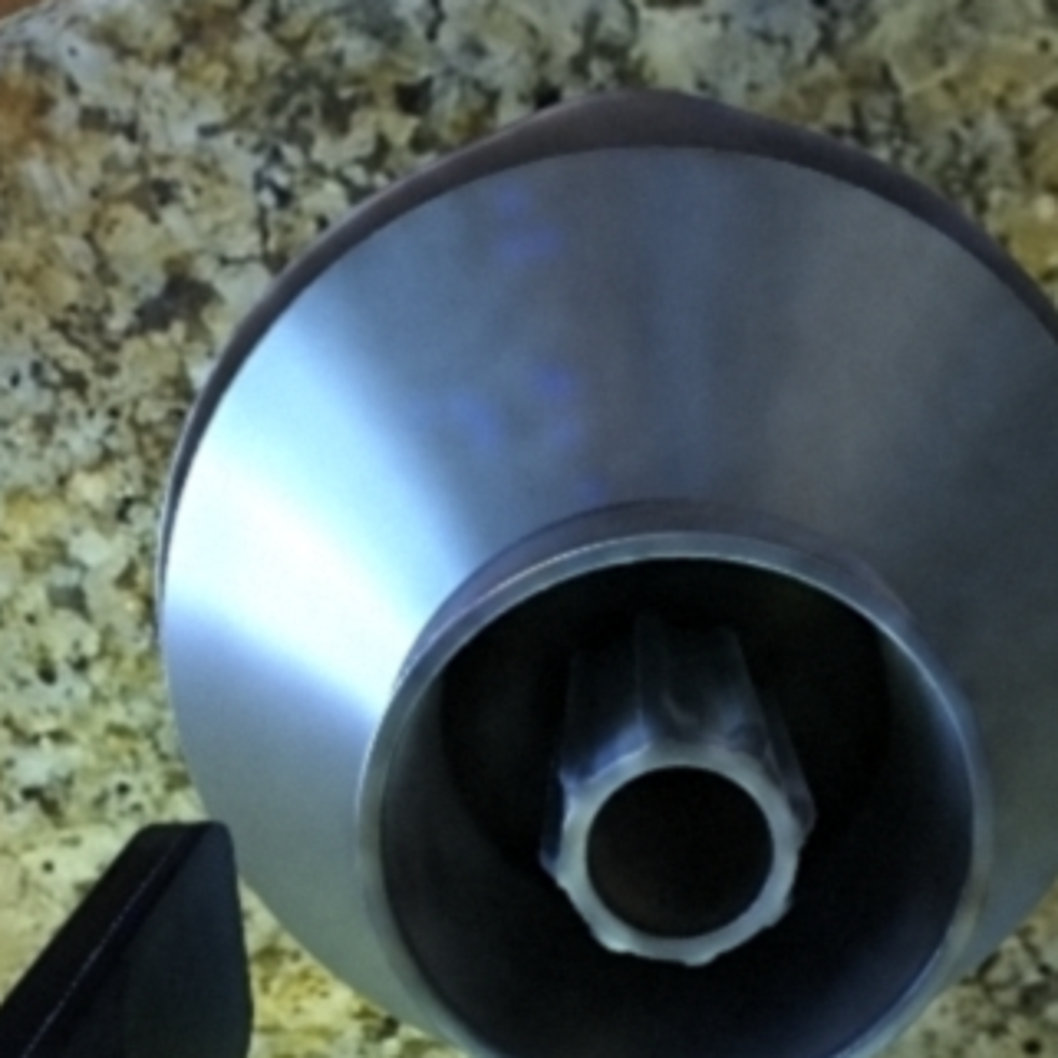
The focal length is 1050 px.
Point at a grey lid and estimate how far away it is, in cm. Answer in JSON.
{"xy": [720, 492], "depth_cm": 9.6}
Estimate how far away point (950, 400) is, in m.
0.11
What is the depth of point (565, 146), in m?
0.13
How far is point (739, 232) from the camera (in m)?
0.12
